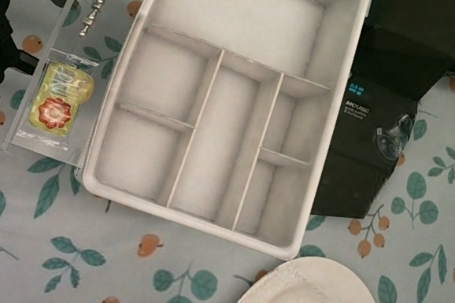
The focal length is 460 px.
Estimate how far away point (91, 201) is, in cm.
49.4
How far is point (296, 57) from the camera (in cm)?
37.4
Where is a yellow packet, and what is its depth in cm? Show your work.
Pixel: (54, 102)
Opposite edges: (41, 142), (78, 56)
Apparent size = sqrt((78 - 41)^2 + (142 - 56)^2) = 94 px
Real size: about 7.3 cm
Distance from the camera = focal length * real size / apparent size = 460 * 7.3 / 94 = 35.7 cm
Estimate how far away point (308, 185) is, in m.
0.303
